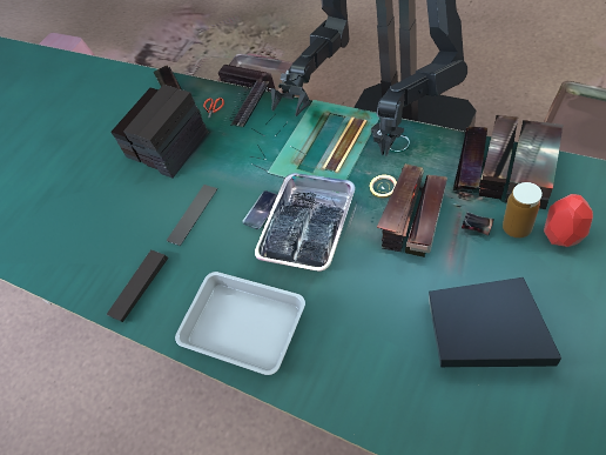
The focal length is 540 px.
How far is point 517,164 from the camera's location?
1732mm

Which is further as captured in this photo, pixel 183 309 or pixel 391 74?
pixel 391 74

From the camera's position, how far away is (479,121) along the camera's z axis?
9.812 ft

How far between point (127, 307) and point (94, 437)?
37.93 inches

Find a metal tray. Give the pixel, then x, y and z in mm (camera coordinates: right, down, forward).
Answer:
[348,192], at (159, -124, 1903)

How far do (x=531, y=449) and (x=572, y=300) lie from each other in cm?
44.8

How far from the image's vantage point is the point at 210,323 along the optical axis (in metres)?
1.73

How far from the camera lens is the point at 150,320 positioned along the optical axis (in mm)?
1777

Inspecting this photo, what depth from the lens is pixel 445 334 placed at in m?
1.50

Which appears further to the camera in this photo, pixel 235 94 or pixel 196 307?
pixel 235 94

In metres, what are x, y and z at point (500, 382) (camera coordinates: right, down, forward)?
(0.538, 0.422, 1.464)

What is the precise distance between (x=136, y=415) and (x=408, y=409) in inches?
56.75

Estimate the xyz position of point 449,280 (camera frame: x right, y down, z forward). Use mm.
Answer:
(450, 163, 1660)

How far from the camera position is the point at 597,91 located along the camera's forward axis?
2298 millimetres

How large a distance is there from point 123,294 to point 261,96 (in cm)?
100.2

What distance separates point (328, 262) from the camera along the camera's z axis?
5.634 ft

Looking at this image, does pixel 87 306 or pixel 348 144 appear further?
pixel 348 144

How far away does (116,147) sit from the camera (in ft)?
7.49
